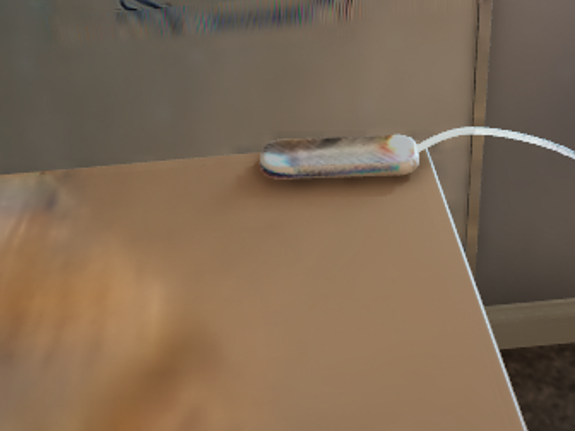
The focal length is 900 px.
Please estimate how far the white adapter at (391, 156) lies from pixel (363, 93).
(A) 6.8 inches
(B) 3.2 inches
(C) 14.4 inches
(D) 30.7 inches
D

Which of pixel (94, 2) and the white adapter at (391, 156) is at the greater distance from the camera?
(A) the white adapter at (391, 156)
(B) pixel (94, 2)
B

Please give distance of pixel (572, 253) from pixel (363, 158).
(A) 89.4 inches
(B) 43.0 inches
B

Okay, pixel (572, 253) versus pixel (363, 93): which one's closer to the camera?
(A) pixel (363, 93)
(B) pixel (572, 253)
A

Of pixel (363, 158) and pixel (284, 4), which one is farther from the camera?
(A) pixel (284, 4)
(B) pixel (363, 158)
A

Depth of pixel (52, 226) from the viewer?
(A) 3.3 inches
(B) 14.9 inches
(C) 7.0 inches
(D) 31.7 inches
B

